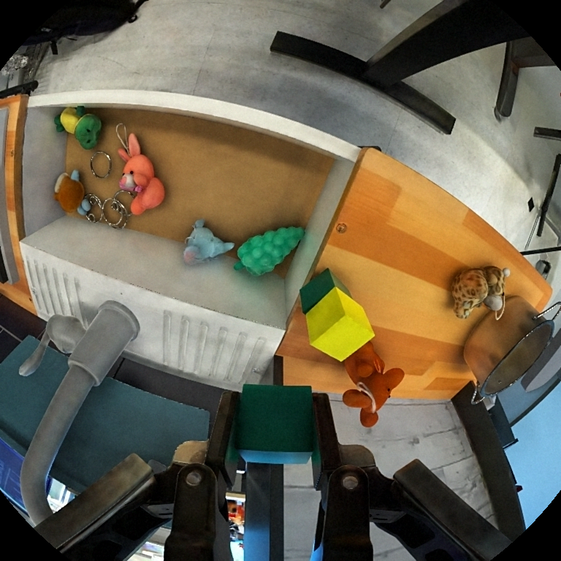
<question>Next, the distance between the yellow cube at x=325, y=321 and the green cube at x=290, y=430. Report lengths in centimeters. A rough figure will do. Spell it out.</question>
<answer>Seven centimetres</answer>
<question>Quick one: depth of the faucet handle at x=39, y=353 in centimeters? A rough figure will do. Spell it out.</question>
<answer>Thirteen centimetres</answer>
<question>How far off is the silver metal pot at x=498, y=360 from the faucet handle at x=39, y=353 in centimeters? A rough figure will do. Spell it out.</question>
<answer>Forty-four centimetres</answer>
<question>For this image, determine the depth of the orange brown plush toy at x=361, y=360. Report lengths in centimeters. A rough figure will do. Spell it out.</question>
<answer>Twenty-one centimetres</answer>
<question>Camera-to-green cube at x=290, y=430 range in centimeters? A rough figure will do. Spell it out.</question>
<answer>Eight centimetres</answer>
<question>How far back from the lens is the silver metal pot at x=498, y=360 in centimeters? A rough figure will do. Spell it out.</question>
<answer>Seventeen centimetres</answer>
